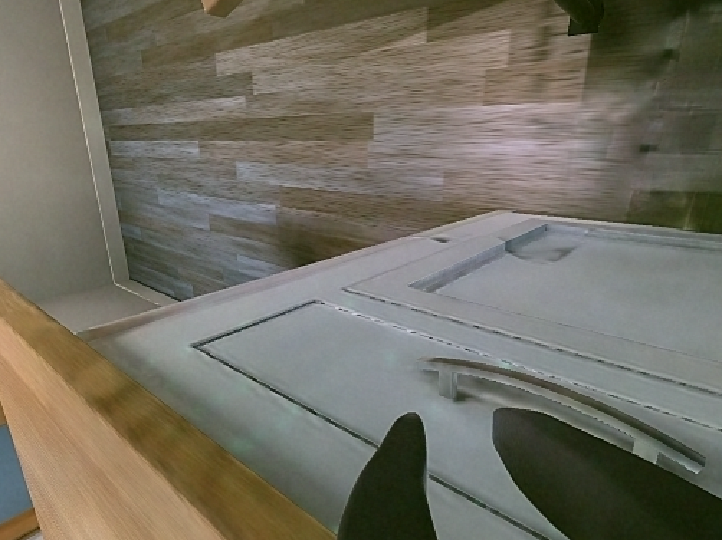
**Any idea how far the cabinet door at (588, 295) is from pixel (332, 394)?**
331 mm

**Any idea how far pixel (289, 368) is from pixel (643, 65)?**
858 mm

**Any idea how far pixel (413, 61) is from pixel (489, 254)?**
674 mm

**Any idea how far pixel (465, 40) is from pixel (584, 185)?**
427 mm

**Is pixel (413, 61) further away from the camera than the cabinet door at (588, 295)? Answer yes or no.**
yes

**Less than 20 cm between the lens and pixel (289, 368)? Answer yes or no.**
no

